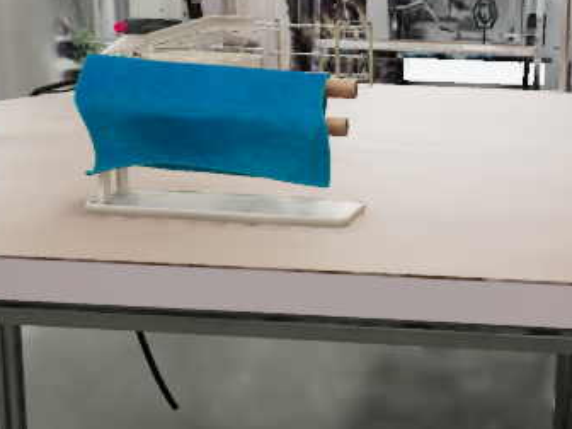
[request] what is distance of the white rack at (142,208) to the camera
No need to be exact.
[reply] The camera sees the white rack at (142,208) at a depth of 95 cm.
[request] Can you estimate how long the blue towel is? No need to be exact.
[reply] Physically, the blue towel is about 22 cm in length.
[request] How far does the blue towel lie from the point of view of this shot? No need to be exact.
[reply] The blue towel lies at roughly 94 cm from the camera.
